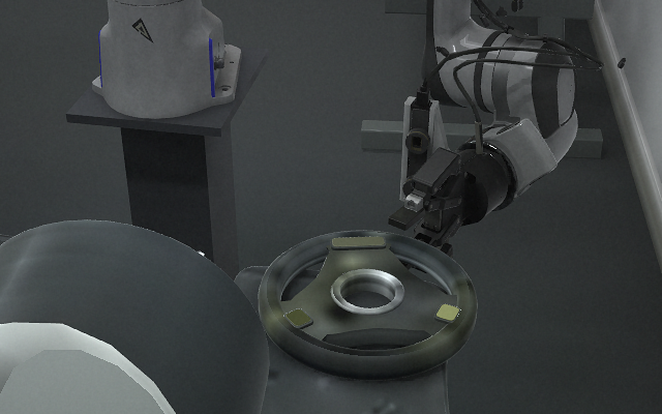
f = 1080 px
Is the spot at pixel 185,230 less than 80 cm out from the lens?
No.
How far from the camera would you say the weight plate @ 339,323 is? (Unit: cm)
99.7 cm.
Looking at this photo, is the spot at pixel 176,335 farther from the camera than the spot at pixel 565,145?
No.
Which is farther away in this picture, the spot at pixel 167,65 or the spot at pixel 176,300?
The spot at pixel 167,65.
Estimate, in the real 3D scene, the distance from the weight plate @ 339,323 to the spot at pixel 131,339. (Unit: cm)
59.2 cm.
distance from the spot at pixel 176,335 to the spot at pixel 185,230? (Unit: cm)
105.4 cm.
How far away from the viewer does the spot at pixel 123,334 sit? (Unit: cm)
41.4 cm.
